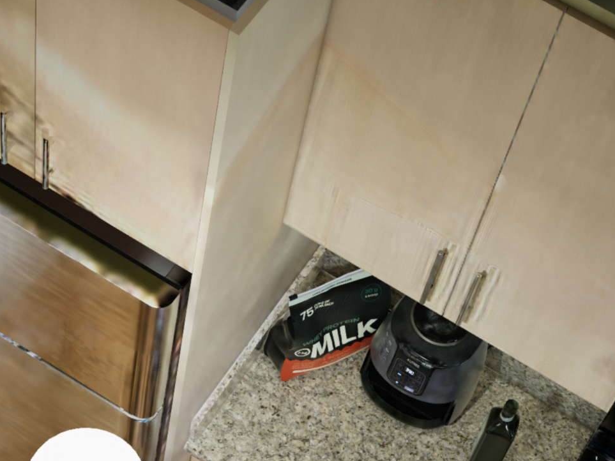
Prompt: Does the point at <567, 315> lie beyond 3 meters of the camera? Reply YES or NO.
Response: YES.

Prompt: Does the point at <51, 356> lie beyond 9 meters of the camera? Reply YES or NO.
Response: NO.

Prompt: Does the dark green oil bottle at <491, 437> lie beyond 6 meters of the camera? Reply YES or NO.
Response: NO.

Prompt: Does the point at <304, 387> lie beyond 3 meters of the camera? Reply YES or NO.
Response: YES.

Prompt: Does the point at <208, 120> lie beyond 2 meters of the camera? Reply YES or NO.
Response: YES.

